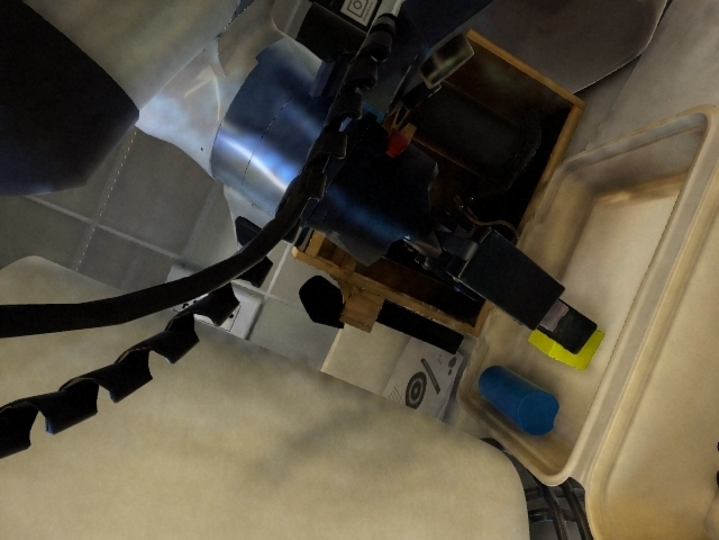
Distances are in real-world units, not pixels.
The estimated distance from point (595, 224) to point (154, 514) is 0.33 metres.
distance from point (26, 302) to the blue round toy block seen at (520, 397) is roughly 0.27 metres
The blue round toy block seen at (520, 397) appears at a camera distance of 0.26 metres.
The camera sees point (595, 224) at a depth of 0.31 metres.
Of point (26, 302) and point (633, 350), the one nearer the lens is point (26, 302).
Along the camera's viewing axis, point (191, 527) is 0.14 metres out.
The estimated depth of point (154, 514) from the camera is 0.14 metres.
